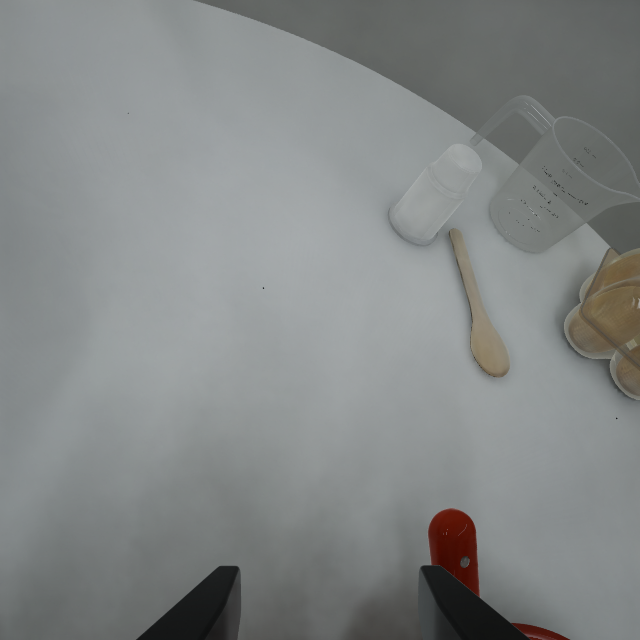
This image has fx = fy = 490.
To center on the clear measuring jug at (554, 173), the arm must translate right.
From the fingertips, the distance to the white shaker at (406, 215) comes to 30.9 cm.
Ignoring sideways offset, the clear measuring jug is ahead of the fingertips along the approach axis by 29.2 cm.
